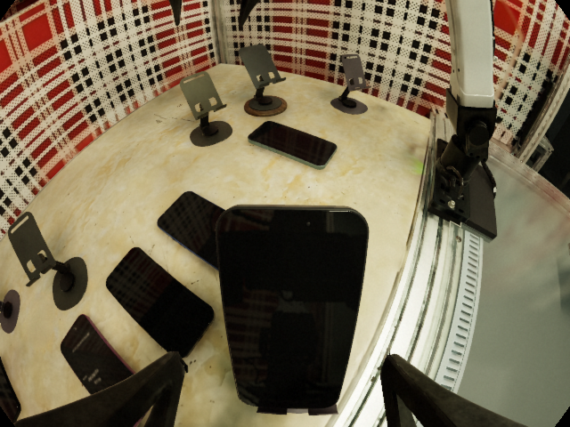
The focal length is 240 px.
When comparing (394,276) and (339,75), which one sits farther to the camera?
(339,75)

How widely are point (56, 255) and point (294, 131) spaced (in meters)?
0.476

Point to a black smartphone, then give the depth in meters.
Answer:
(134, 286), 0.233 meters

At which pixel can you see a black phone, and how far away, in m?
(279,334), 0.116 m

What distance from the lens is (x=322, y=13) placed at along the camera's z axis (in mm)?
484

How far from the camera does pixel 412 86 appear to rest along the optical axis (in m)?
0.521

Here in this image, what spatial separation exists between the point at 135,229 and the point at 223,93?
1.352ft

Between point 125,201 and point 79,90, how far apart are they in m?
0.411

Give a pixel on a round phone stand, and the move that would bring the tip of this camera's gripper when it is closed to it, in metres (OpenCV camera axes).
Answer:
(356, 72), offset (0.155, -0.372, 0.347)

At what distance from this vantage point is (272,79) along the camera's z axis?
16.93 inches

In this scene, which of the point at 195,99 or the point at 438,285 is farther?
the point at 195,99

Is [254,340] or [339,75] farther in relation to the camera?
[339,75]

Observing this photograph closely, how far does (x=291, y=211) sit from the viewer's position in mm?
104

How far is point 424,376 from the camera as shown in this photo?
2.41 inches

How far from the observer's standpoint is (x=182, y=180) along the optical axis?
0.351 m

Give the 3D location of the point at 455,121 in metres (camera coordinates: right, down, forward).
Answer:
(0.235, -0.127, 0.250)

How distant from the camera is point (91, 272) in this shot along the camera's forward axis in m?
0.250

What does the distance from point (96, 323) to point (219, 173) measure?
0.284 metres

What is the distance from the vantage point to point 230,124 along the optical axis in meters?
0.442

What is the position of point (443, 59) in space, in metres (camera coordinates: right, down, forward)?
(0.399, -0.390, 0.414)
